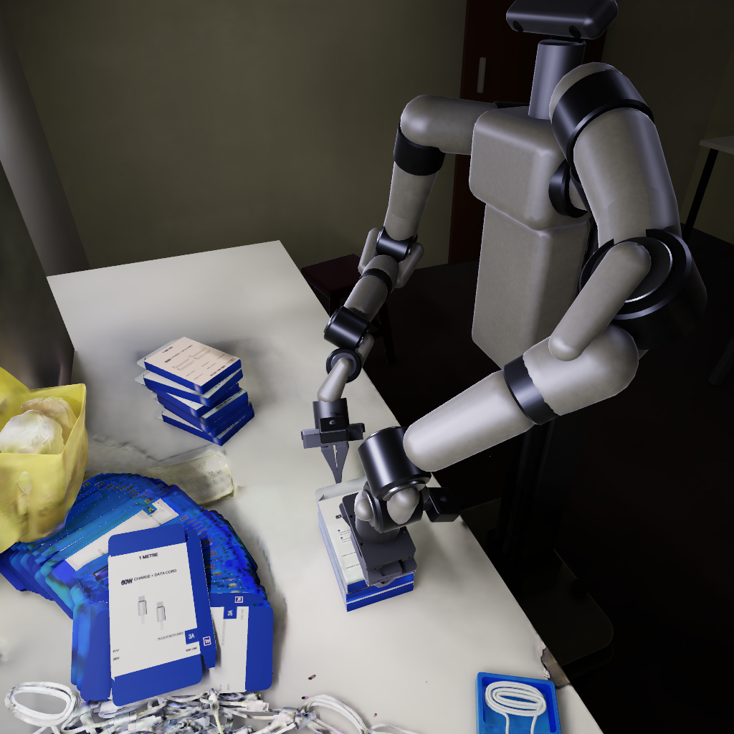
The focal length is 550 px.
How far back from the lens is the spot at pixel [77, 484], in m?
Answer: ~0.820 m
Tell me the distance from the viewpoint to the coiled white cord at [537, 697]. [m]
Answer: ~0.649 m
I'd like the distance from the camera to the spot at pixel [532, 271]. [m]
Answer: ~0.815 m
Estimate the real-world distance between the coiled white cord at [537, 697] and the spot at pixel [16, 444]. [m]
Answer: ~0.717 m
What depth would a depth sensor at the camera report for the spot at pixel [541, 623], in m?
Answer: ~1.314 m
